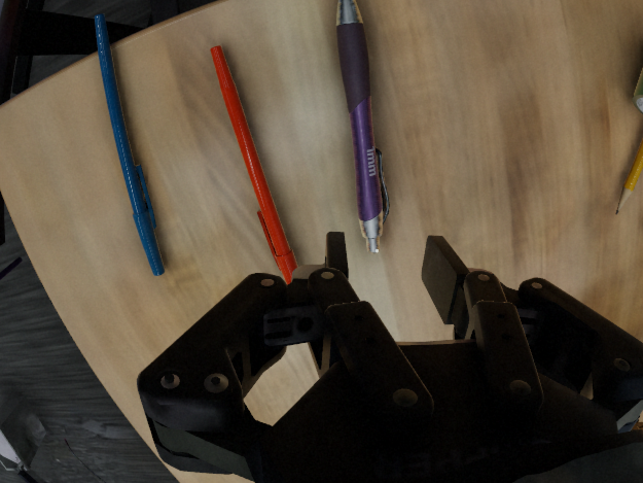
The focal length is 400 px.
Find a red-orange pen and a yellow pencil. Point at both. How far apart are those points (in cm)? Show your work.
Red-orange pen: pixel (245, 148), depth ≈ 19.5 cm
Yellow pencil: pixel (639, 166), depth ≈ 19.4 cm
Gap across the image ≈ 23.3 cm
Depth gap = 19.5 − 19.4 = 0.1 cm
Straight-line distance = √(gap across the image² + depth gap²) = √(23.3² + 0.1²) = 23.3 cm
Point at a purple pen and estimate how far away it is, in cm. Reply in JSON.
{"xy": [355, 73], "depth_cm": 17.7}
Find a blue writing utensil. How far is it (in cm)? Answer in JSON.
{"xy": [110, 92], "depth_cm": 18.4}
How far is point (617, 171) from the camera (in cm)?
20.6
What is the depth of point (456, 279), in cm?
13.3
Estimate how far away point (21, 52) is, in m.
0.490
